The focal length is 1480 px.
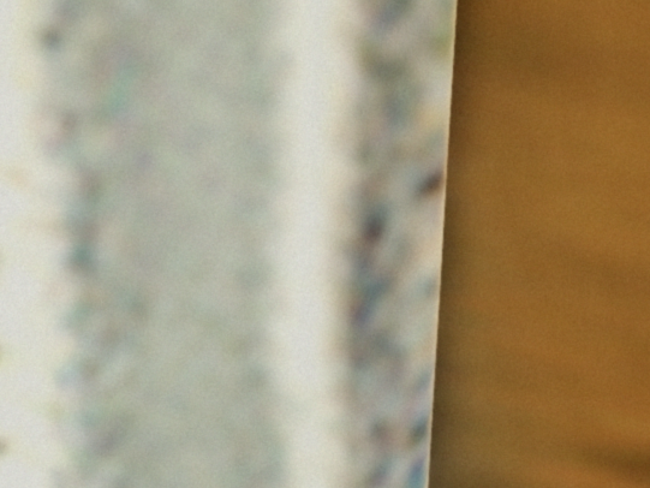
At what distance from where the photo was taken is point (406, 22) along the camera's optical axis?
0.251ft

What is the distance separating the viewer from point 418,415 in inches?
3.28

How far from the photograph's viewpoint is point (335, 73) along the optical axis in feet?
0.250

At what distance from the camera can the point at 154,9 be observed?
0.245 ft

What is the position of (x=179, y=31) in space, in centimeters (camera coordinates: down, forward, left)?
(-1.1, 7.5, 0.7)

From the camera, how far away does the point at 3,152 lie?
7.4 centimetres

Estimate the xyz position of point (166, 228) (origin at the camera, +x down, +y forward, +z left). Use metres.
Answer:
(-0.001, 0.077, 0.008)

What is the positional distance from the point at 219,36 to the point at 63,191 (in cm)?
1.1

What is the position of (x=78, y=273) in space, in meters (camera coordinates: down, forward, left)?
(0.002, 0.076, 0.013)

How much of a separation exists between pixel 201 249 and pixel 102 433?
0.037 ft

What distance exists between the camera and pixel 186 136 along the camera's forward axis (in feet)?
0.251

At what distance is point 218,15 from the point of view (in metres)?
0.075

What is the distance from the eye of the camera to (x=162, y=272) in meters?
0.078

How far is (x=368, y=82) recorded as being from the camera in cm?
7.6

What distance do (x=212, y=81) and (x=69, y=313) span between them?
14 mm

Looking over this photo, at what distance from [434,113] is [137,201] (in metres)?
0.016
